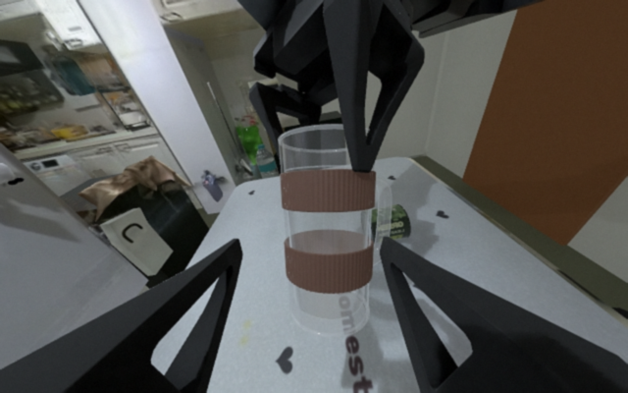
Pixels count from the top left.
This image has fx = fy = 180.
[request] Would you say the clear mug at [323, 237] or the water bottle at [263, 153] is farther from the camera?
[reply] It's the water bottle.
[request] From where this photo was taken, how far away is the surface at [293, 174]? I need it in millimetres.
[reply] It's about 112 millimetres away.
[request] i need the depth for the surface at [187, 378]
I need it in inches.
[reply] 2.8 inches.
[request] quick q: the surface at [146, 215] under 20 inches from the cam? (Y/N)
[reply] N
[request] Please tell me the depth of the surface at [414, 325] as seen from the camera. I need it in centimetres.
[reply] 8.4 centimetres, roughly.
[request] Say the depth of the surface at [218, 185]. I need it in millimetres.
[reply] It's about 1803 millimetres away.
